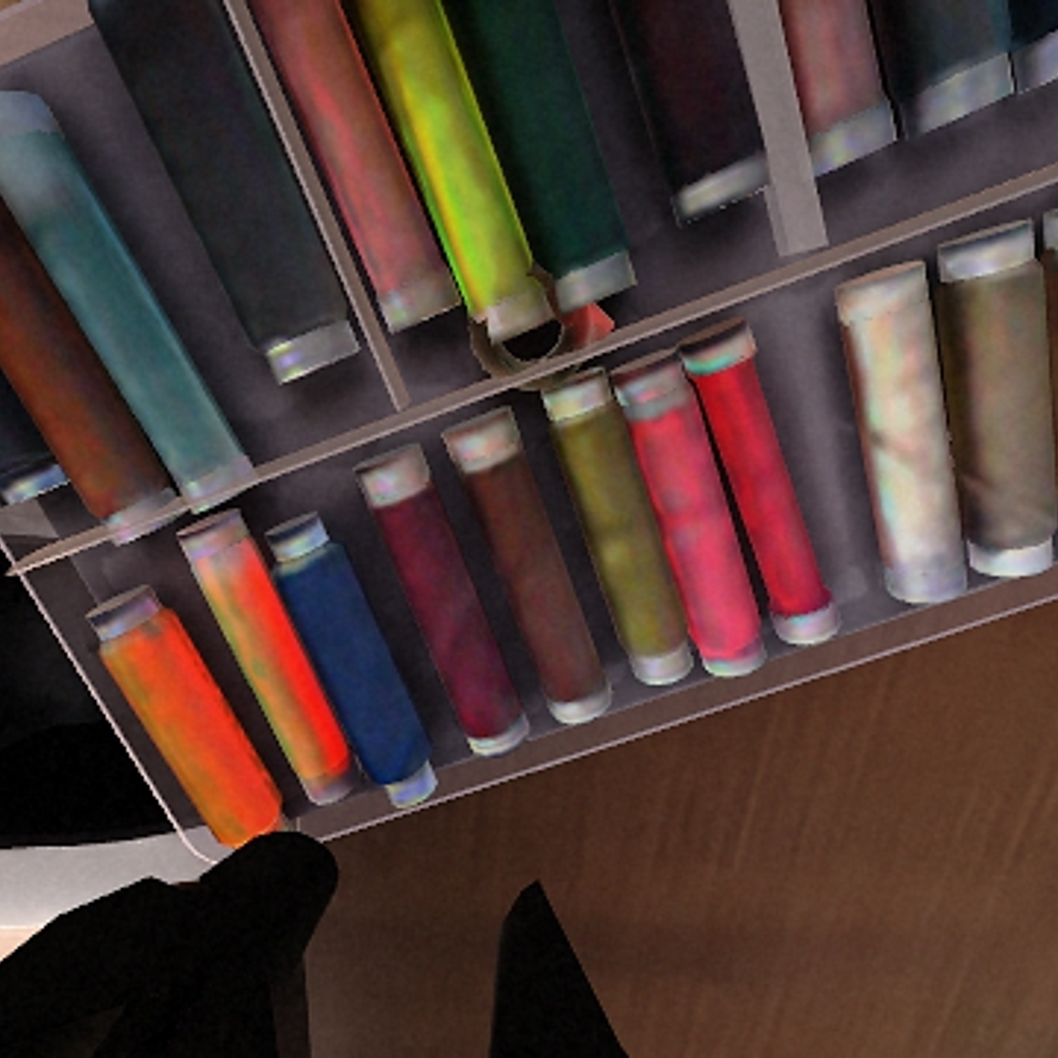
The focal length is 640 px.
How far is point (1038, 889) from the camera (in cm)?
19.6
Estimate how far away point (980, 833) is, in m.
0.189
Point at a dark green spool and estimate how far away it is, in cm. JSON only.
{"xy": [506, 57], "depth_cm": 9.3}
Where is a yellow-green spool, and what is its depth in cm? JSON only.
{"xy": [451, 195], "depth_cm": 10.0}
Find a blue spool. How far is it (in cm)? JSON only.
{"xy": [360, 689], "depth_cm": 12.1}
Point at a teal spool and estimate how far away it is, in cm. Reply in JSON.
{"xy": [180, 409], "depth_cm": 10.8}
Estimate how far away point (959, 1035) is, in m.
0.213
